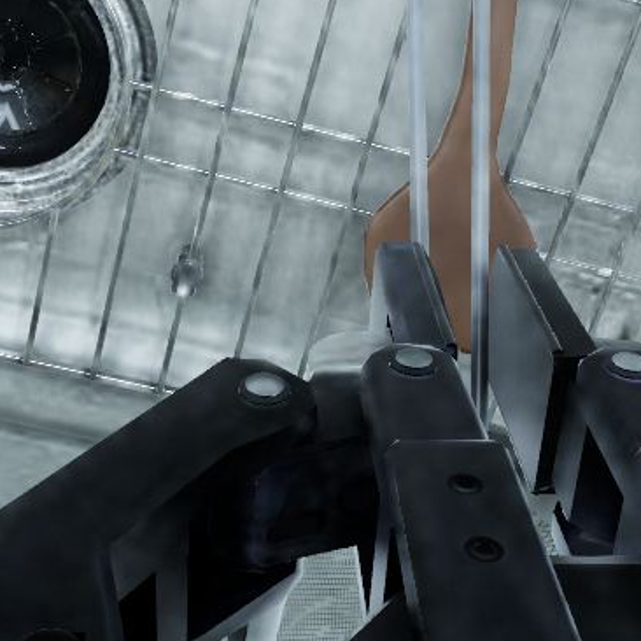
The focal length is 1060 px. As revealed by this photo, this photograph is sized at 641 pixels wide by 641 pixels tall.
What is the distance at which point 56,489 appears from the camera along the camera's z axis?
0.100 meters

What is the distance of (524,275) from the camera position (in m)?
0.156

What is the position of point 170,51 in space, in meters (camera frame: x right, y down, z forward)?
(-0.058, -0.104, 0.402)

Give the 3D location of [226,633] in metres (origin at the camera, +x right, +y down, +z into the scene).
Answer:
(-0.011, 0.035, 0.122)

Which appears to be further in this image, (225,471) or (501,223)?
(501,223)

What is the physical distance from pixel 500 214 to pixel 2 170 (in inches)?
7.81

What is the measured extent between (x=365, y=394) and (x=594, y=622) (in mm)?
39

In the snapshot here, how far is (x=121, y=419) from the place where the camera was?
43.3cm

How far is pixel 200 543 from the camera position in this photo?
129 millimetres

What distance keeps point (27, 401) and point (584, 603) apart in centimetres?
36.1

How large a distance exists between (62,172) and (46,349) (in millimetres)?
74

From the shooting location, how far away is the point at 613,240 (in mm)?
438

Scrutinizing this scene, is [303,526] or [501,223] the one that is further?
[501,223]

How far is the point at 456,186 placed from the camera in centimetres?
39.0

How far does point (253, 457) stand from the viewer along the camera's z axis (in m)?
0.112

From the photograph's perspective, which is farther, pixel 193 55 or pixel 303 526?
pixel 193 55

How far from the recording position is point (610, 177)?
42.7 centimetres
